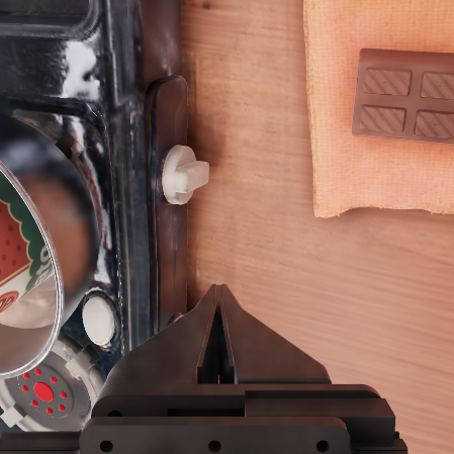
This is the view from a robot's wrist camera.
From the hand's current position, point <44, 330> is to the left.
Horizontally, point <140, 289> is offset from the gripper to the left.
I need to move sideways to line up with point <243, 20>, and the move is 10 millimetres right.
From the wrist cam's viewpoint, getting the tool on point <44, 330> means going down.
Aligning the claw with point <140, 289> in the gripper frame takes 38 millimetres left and 15 millimetres down.
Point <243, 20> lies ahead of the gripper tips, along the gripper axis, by 65 millimetres.
